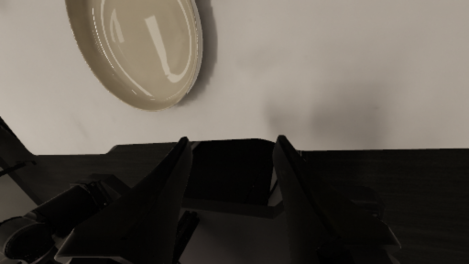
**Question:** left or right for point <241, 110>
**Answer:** It's right for point <241, 110>.

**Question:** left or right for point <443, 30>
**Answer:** It's right for point <443, 30>.

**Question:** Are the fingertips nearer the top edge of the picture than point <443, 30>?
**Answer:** No.

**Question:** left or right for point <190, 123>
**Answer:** It's left for point <190, 123>.

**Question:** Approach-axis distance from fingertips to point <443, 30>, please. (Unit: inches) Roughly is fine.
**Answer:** About 4 inches.

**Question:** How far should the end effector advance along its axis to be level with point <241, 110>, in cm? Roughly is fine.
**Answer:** Something like 12 centimeters.

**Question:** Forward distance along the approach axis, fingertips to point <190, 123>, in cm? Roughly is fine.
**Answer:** Close to 14 centimeters.

